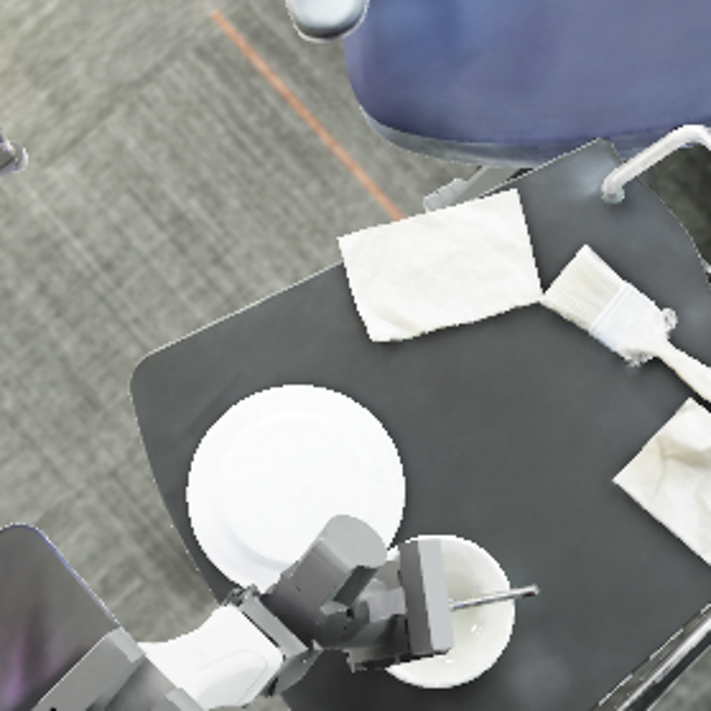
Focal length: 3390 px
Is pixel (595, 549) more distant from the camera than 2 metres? Yes.
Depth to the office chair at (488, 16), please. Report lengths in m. About 3.32 metres.
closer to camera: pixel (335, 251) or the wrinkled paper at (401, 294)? The wrinkled paper at (401, 294).
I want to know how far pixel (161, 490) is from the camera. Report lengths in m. About 3.03 metres.
